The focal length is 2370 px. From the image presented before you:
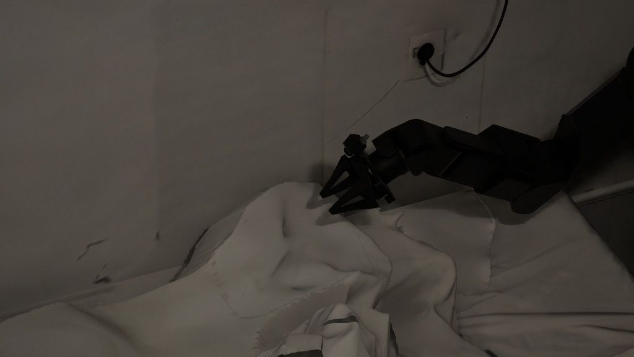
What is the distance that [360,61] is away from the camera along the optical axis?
404.4cm

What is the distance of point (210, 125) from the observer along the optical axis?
3.99 m

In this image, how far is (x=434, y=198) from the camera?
432.3 centimetres

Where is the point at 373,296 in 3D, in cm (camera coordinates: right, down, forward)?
(9.3, 19.6, 393.0)

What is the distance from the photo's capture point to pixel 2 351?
387.9cm

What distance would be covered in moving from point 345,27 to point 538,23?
1.277 ft

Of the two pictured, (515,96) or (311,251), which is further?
(515,96)

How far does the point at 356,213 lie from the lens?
4.18 meters

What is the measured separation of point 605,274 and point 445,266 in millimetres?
319

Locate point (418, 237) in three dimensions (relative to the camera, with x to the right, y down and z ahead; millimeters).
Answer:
(182, 106, 4237)

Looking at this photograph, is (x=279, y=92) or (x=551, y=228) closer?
(x=279, y=92)

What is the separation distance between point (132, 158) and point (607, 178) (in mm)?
1010

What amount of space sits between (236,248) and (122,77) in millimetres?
350

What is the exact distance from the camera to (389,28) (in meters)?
4.03

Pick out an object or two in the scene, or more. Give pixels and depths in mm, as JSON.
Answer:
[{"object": "wall socket", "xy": [421, 39], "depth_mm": 4064}, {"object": "white towel", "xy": [312, 261], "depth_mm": 3947}]

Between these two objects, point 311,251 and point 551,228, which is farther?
point 551,228

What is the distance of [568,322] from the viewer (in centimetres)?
408.2

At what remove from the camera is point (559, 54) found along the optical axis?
4234mm
